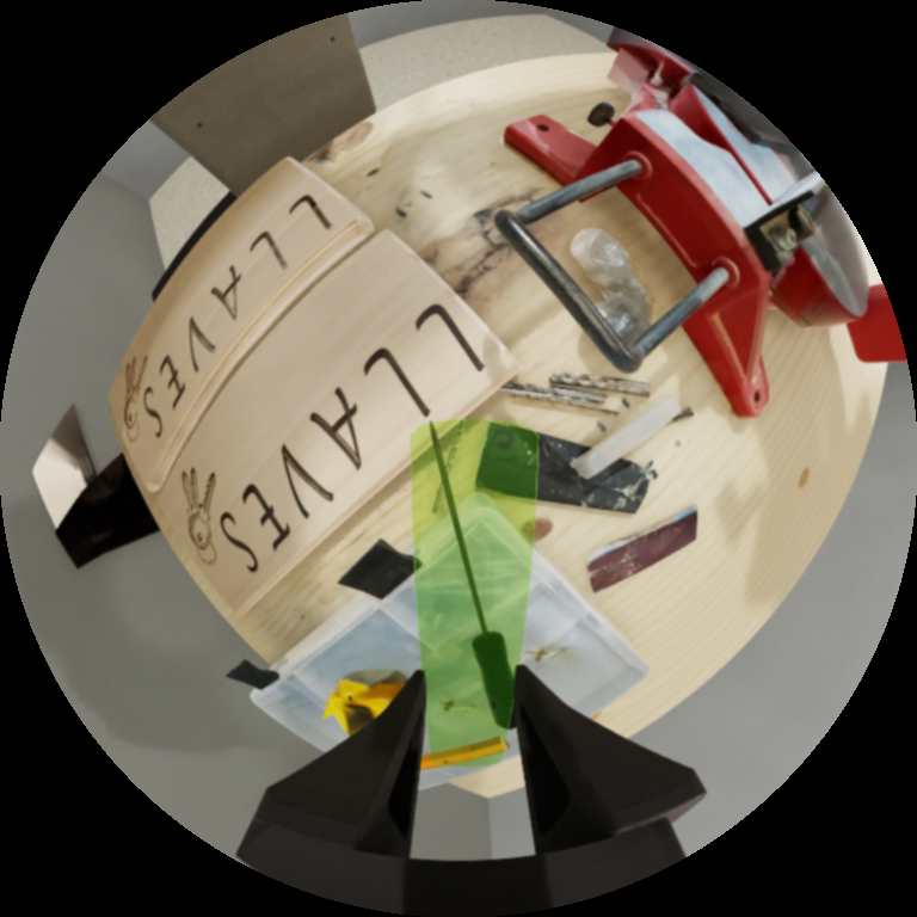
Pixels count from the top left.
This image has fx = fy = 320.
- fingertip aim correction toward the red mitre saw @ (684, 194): Right by 123 mm, then up by 226 mm
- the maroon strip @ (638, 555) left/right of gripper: Right
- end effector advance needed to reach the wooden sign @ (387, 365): 92 mm
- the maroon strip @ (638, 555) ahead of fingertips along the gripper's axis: 106 mm
